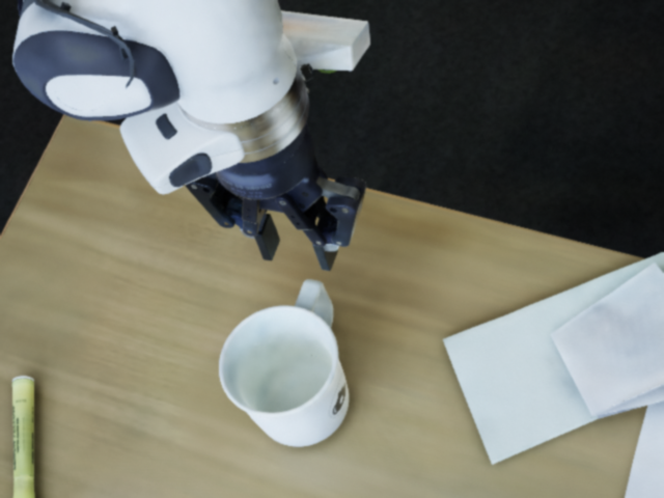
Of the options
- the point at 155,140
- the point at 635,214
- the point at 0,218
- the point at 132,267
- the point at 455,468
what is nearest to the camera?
the point at 155,140

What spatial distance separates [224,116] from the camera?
4.196ft

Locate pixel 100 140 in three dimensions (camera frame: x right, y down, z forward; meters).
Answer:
(-0.210, -0.098, 1.724)

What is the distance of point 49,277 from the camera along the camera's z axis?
1.666 metres

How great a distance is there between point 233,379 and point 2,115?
1300mm

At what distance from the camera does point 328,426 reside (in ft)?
4.955

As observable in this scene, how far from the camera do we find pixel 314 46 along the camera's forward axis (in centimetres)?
136.4

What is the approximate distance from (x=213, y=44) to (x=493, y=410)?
437 mm

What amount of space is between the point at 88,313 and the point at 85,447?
125 mm

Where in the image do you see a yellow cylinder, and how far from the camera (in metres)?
(21, 465), 1.564 metres

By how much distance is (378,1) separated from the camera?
2.648 meters

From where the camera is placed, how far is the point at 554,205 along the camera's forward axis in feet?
7.980

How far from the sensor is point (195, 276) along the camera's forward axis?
1.634m

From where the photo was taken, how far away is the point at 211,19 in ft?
3.948

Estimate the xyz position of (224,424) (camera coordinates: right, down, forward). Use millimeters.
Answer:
(-88, 144, 1560)

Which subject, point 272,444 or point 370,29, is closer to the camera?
point 272,444

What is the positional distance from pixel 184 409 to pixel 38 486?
0.136 metres

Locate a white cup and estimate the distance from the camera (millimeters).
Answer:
(275,347), 1535 millimeters

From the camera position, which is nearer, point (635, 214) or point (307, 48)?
point (307, 48)
